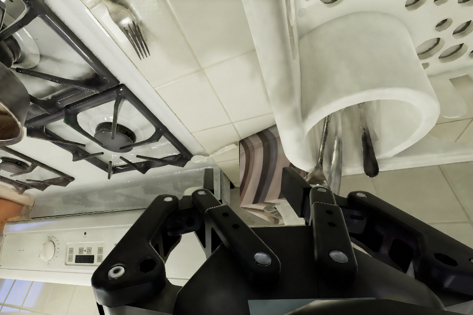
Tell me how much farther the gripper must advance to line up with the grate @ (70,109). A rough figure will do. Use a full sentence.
The axial distance from the jaws to the grate @ (70,109) is 0.22 m.
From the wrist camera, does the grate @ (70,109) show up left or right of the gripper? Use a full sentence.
Relative to the end effector, the grate @ (70,109) falls on the left.
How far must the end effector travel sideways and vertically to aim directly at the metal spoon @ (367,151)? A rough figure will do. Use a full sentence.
Aligning the claw with the metal spoon @ (367,151) in the gripper frame takes 0.14 m to the right and 0.00 m up.
